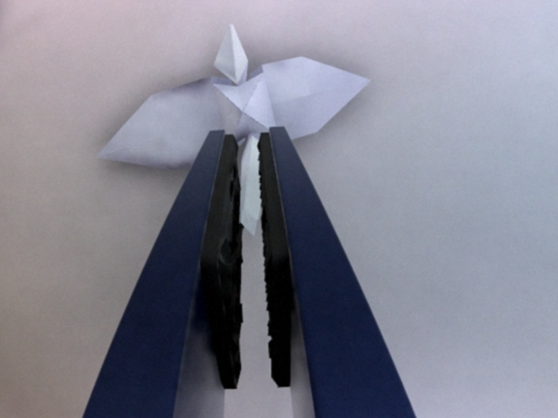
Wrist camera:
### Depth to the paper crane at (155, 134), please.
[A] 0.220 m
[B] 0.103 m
B

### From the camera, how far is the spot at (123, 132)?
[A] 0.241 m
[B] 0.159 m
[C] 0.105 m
C

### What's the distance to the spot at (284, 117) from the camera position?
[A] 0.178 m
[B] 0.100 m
B

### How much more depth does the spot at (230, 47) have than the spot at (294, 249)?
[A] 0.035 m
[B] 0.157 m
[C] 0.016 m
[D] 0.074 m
A

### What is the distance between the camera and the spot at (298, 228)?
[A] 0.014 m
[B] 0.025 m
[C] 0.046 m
C

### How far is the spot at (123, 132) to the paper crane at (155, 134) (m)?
0.011 m.

